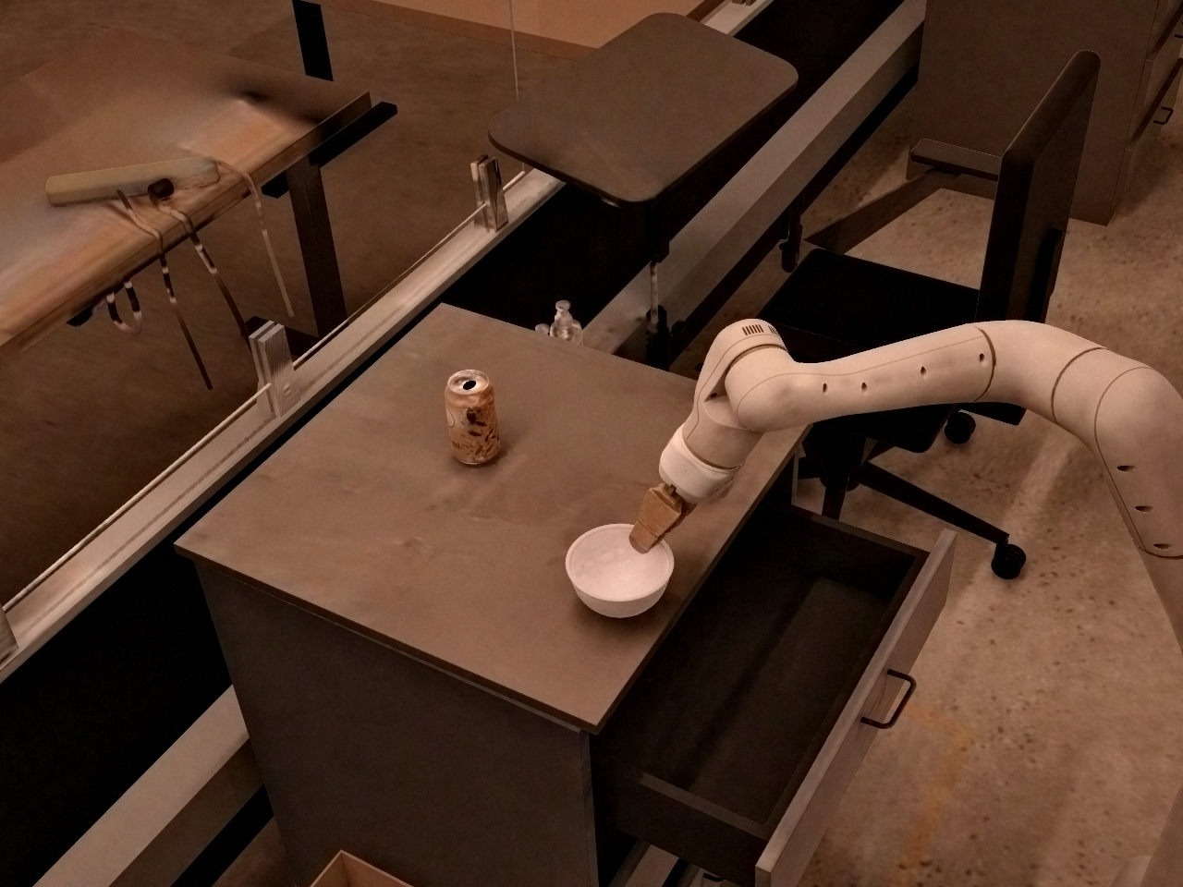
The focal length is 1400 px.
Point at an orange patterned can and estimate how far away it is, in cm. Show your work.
Location: (475, 387)
Opposite edges: (466, 369), (477, 463)
Size in pixels = sqrt((477 - 466)^2 + (463 - 369)^2) = 95 px
Actual size: about 12.7 cm
Distance from the camera = focal length * actual size / size in pixels = 1400 * 12.7 / 95 = 187.2 cm
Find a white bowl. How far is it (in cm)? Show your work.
Location: (632, 573)
Opposite edges: (571, 546), (663, 592)
Size in pixels = sqrt((663 - 571)^2 + (592 - 546)^2) = 103 px
Actual size: about 12.5 cm
Distance from the camera = focal length * actual size / size in pixels = 1400 * 12.5 / 103 = 169.9 cm
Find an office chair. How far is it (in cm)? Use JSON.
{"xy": [848, 291], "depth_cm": 282.3}
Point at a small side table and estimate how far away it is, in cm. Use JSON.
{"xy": [658, 93], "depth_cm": 240.6}
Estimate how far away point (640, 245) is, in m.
2.987
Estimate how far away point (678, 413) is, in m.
1.949
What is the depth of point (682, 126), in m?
2.350
